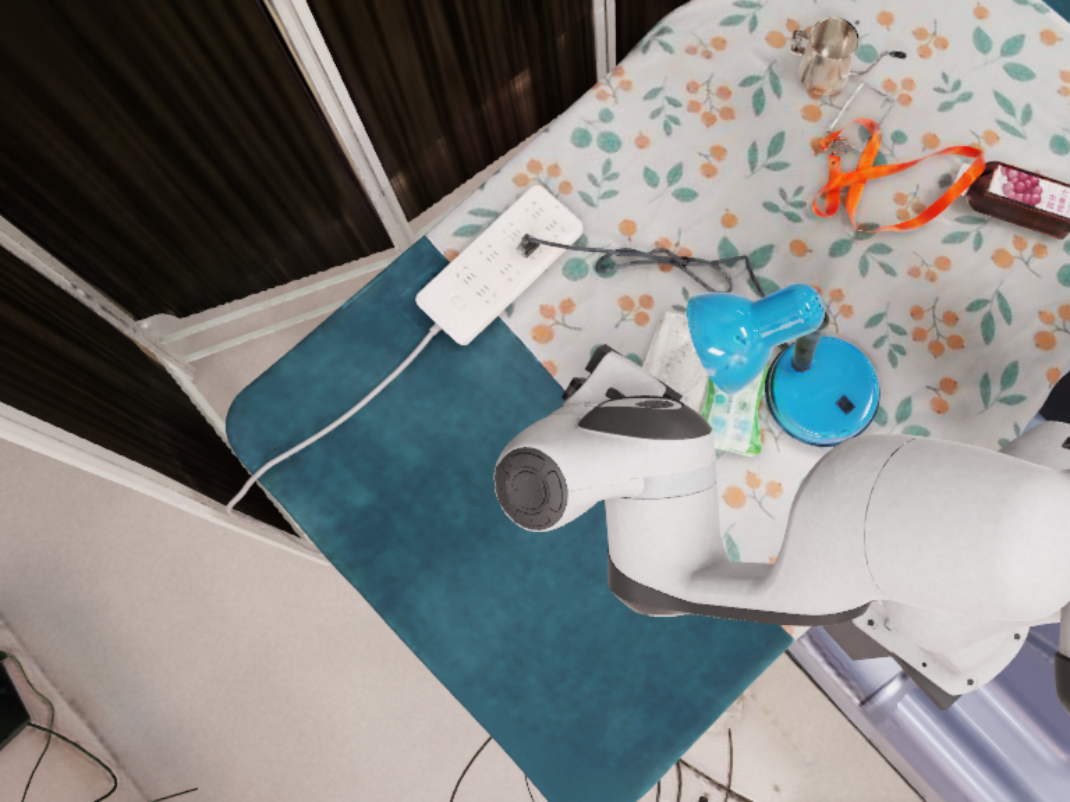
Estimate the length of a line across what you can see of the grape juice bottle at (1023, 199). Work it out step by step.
Actual size ≈ 7.1 cm
Endpoints: (1015, 224), (1032, 172)
Apparent size = √((1032 − 1015)² + (224 − 172)²) = 55 px
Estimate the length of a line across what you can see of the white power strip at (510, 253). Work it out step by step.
Actual size ≈ 24.3 cm
Endpoints: (429, 331), (562, 204)
Apparent size = √((562 − 429)² + (331 − 204)²) = 184 px
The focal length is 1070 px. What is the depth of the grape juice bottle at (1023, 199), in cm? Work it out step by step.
Distance = focal length × actual size / apparent size = 1070 × 7.1 / 55 = 138.1 cm
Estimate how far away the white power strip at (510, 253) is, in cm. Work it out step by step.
Distance = focal length × actual size / apparent size = 1070 × 24.3 / 184 = 141.3 cm
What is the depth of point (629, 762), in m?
1.274
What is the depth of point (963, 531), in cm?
62.3
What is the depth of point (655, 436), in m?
0.856
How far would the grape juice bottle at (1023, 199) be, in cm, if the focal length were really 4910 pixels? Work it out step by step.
Distance = focal length × actual size / apparent size = 4910 × 7.1 / 55 = 633.8 cm
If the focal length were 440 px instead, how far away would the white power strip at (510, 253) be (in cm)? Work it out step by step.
Distance = focal length × actual size / apparent size = 440 × 24.3 / 184 = 58.1 cm
